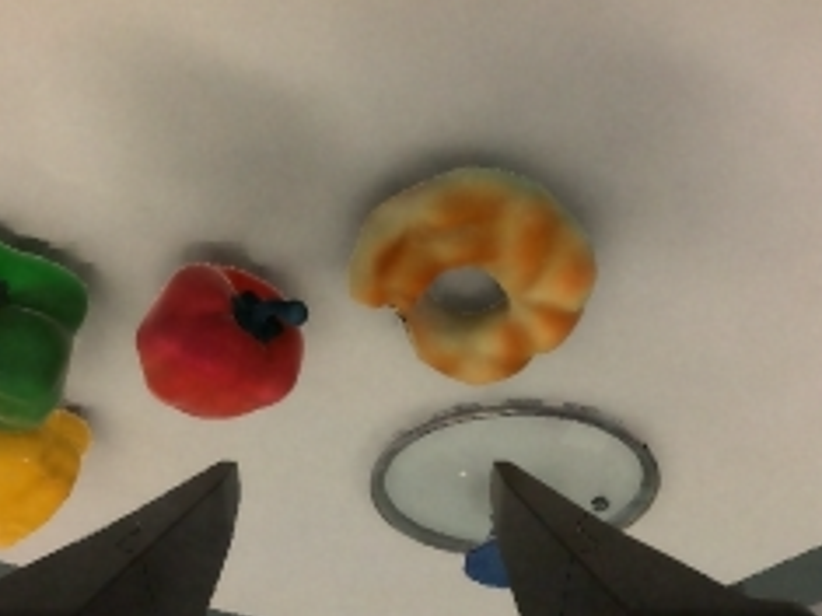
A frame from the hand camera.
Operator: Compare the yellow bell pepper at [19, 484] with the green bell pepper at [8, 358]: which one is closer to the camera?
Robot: Pretty sure it's the green bell pepper.
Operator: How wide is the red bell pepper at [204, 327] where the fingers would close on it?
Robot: Around 66 mm, I'd say.
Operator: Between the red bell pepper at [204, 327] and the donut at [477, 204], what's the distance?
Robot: Estimated: 110 mm.
